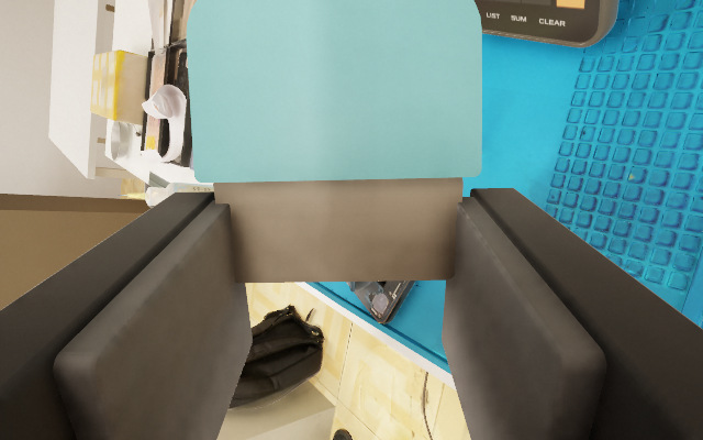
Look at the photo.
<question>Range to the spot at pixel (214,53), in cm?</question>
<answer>~5.5 cm</answer>
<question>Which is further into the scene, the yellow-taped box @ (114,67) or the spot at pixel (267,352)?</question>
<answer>the spot at pixel (267,352)</answer>
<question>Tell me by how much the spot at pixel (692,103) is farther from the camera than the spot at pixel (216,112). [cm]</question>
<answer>~10.7 cm</answer>
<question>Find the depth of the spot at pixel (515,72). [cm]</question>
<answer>~21.9 cm</answer>
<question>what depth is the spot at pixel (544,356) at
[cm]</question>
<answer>~3.1 cm</answer>
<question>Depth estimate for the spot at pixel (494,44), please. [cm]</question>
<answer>~22.8 cm</answer>
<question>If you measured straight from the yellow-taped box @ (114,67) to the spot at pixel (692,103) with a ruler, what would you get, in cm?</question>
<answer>~76.3 cm</answer>
